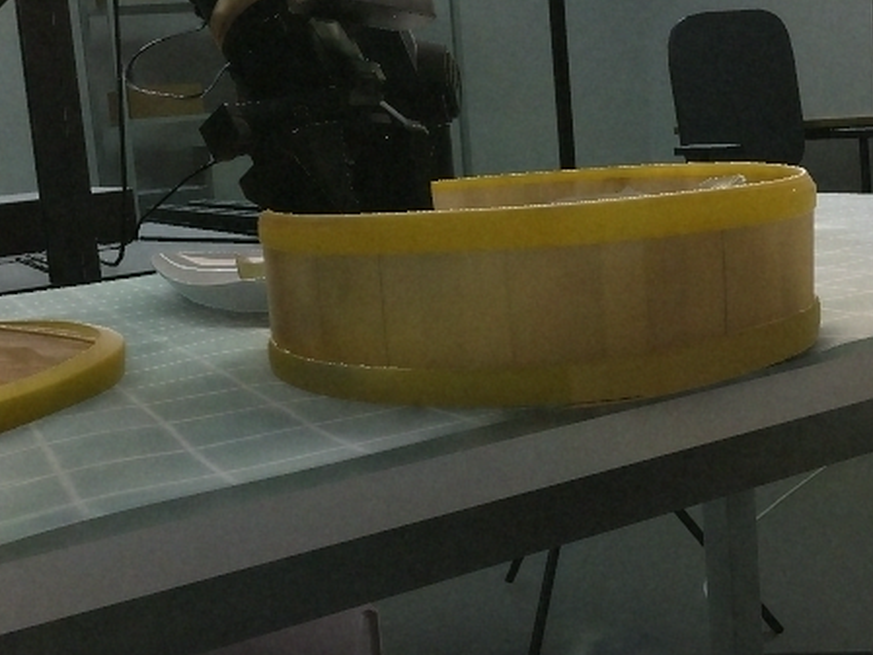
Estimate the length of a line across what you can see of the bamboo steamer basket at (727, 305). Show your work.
True span ≈ 22.9 cm
Edges: (269, 310), (814, 271)
Apparent span = √((814 − 269)² + (310 − 271)²) = 546 px
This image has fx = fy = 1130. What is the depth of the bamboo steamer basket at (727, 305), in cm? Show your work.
Distance = focal length × true span / apparent span = 1130 × 22.9 / 546 = 47.4 cm
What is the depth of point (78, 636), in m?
0.391
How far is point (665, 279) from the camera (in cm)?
42.4
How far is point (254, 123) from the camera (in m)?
0.516
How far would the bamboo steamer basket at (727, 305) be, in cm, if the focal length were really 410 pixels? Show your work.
Distance = focal length × true span / apparent span = 410 × 22.9 / 546 = 17.2 cm
